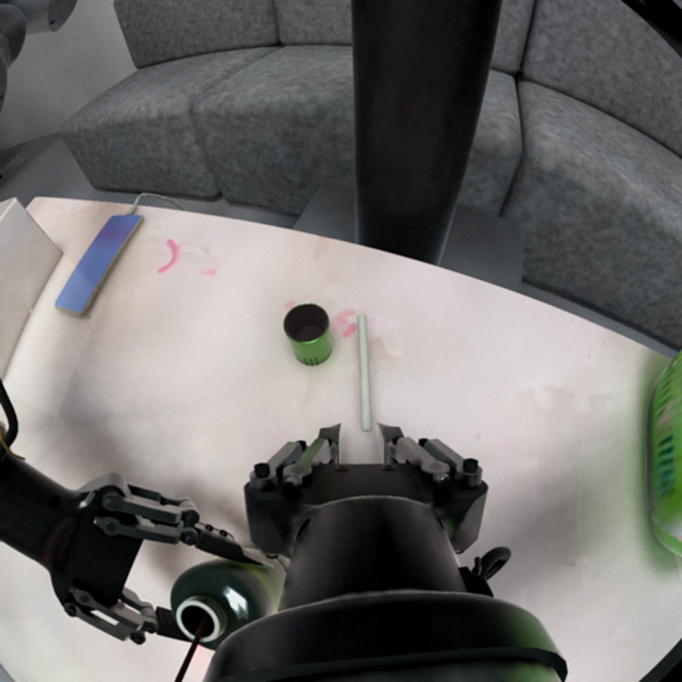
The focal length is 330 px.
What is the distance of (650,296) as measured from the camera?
2.103 ft

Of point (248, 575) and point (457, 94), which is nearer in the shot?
point (248, 575)

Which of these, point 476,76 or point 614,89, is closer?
point 476,76

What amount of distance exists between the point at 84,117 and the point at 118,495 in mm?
1489

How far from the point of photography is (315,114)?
0.644m

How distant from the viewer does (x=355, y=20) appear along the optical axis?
186mm

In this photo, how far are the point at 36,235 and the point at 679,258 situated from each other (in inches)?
50.37

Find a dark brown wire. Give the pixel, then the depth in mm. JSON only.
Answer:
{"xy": [193, 650], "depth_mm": 98}

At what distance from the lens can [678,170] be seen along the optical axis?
554 millimetres

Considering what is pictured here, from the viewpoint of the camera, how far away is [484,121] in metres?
0.556

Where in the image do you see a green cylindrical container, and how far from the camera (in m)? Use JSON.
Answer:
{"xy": [312, 317], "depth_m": 0.273}

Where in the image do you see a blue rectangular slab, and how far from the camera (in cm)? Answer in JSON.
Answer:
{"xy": [74, 303], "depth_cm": 32.5}

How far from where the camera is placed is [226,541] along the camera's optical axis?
161 mm

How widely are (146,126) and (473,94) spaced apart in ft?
3.449

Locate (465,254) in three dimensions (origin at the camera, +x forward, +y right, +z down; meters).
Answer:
(0.602, 0.242, -0.169)

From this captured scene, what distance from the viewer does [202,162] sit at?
909mm

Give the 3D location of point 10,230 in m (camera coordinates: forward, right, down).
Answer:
(0.270, -0.440, -0.147)

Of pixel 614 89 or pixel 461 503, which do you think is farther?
pixel 614 89

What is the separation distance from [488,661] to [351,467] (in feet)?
0.357

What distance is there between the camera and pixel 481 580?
5.7cm

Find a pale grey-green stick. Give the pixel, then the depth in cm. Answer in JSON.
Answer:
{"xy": [365, 399], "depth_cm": 26.1}
